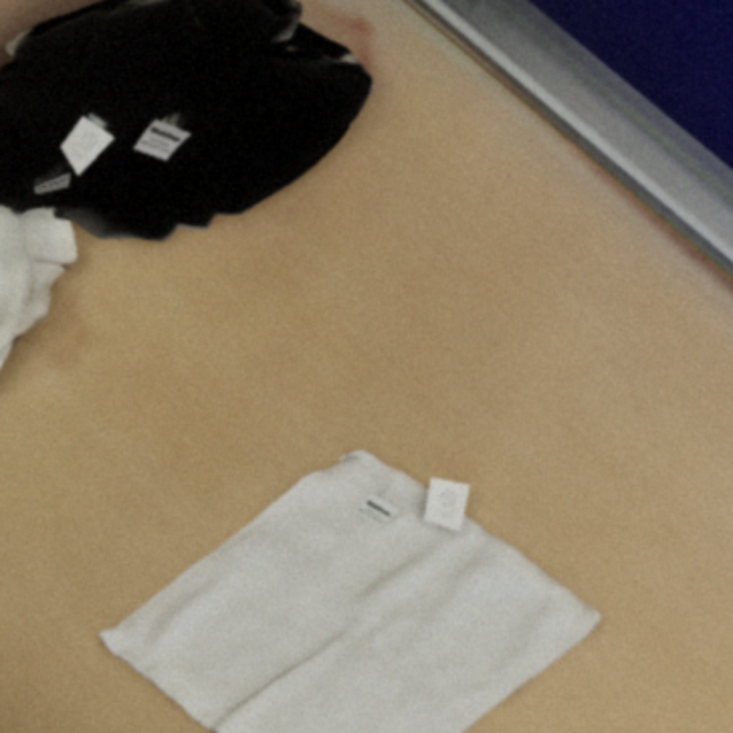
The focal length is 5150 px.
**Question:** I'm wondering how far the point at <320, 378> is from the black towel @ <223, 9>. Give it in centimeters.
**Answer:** 39 centimeters

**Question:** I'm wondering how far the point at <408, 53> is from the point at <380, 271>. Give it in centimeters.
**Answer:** 30 centimeters

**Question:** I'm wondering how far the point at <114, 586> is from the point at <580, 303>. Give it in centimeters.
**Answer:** 50 centimeters

